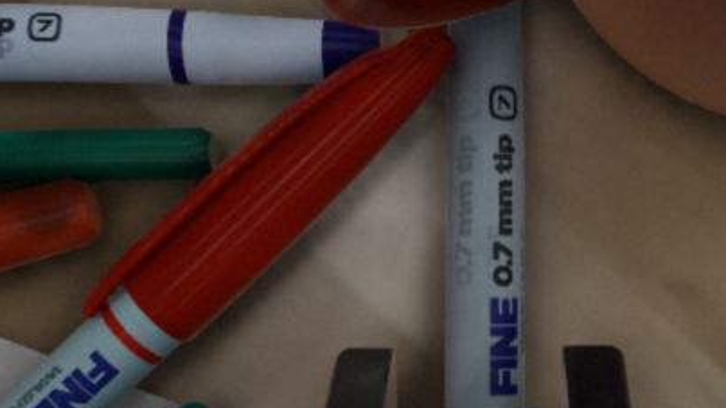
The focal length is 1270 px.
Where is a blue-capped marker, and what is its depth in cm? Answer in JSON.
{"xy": [473, 250], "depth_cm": 16.6}
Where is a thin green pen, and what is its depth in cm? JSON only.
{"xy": [29, 162], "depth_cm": 17.0}
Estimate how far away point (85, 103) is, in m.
0.18
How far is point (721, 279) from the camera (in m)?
0.18
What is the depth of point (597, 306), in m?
0.18
